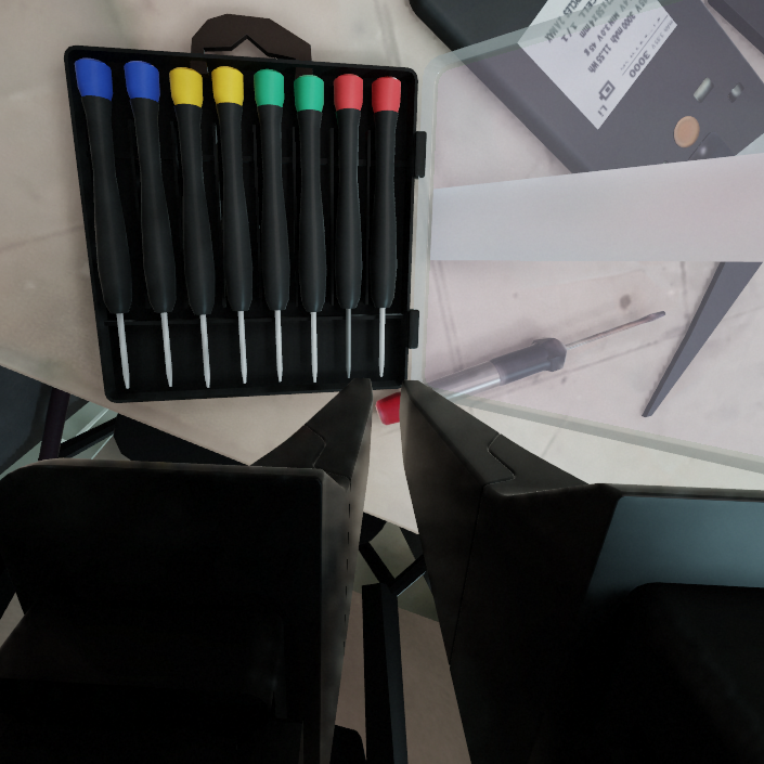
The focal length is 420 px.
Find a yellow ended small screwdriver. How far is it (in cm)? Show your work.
Location: (188, 86)
Endpoints: (185, 67), (209, 382)
Size in the image = √((209 − 185)² + (382 − 67)²) = 316 px
Actual size ≈ 10.8 cm
Distance = focal length × actual size / size in the image = 420 × 10.8 / 316 = 14.4 cm
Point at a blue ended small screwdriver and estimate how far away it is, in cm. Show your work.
Location: (160, 245)
Endpoints: (140, 60), (172, 385)
Size in the image = √((172 − 140)² + (385 − 60)²) = 327 px
Actual size ≈ 11.0 cm
Distance = focal length × actual size / size in the image = 420 × 11.0 / 327 = 14.1 cm
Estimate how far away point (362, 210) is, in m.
0.167
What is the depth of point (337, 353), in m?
0.177
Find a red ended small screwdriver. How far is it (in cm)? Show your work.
Location: (385, 255)
Endpoints: (382, 372), (386, 76)
Size in the image = √((386 − 382)² + (372 − 76)²) = 296 px
Actual size ≈ 10.9 cm
Distance = focal length × actual size / size in the image = 420 × 10.9 / 296 = 15.5 cm
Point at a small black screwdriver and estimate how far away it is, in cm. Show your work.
Location: (347, 105)
Endpoints: (348, 73), (348, 377)
Size in the image = 377 − 73 = 304 px
Actual size ≈ 11.0 cm
Distance = focal length × actual size / size in the image = 420 × 11.0 / 304 = 15.2 cm
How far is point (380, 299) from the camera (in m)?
0.166
